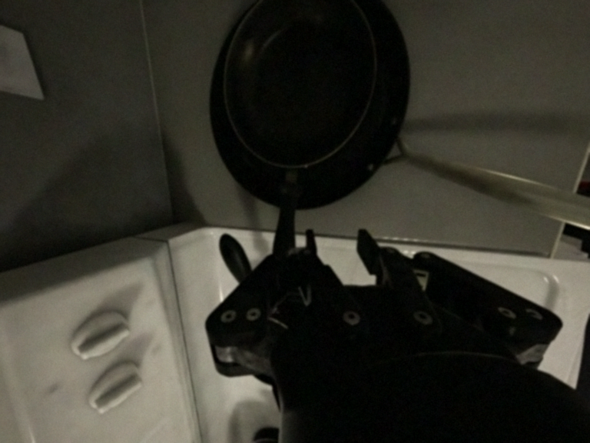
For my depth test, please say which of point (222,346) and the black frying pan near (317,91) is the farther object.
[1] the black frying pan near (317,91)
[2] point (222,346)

1

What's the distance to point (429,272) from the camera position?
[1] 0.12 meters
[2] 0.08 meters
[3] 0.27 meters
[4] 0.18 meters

1

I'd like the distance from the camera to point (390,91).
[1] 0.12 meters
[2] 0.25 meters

2

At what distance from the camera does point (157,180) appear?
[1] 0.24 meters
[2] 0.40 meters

2

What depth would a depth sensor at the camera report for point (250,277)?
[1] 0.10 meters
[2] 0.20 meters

1

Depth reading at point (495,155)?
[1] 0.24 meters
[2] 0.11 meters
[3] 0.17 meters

1

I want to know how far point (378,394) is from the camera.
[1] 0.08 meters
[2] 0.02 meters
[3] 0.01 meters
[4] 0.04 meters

4

